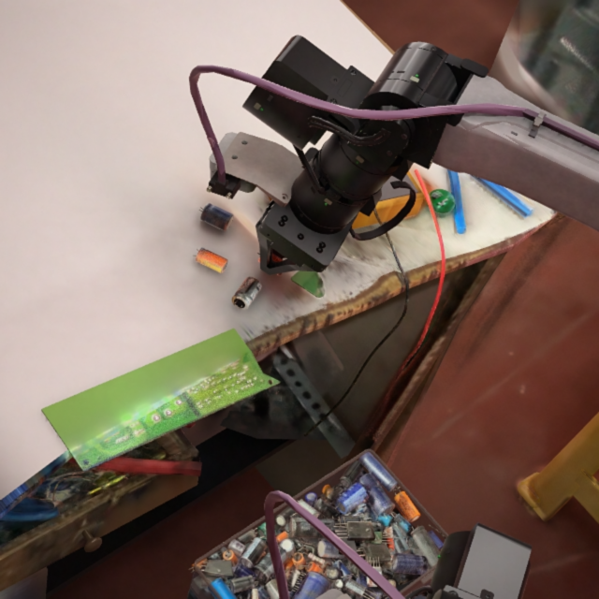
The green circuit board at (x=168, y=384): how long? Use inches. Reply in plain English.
From one end to the other, the green circuit board at (x=168, y=384) is roughly 7.1 in.
